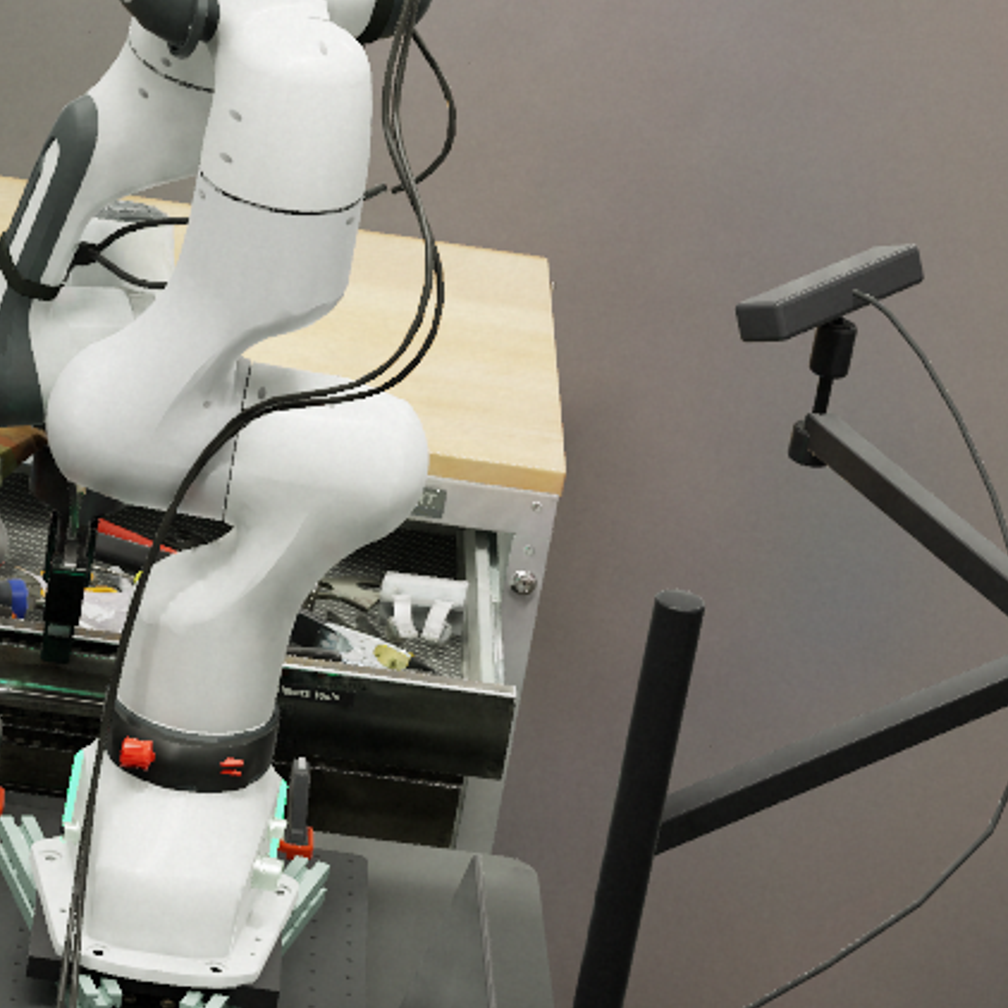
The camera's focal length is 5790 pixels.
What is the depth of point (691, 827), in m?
3.67
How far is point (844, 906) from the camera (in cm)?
542.3
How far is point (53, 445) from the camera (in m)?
3.86
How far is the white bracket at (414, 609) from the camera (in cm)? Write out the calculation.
True span: about 6.7 cm
Edge pixels: (380, 605), (465, 615)
Span in pixels = sqrt((465 - 380)^2 + (615 - 605)^2) = 86 px
Depth = focal length * true span / span in pixels = 5790 * 6.7 / 86 = 451.1 cm
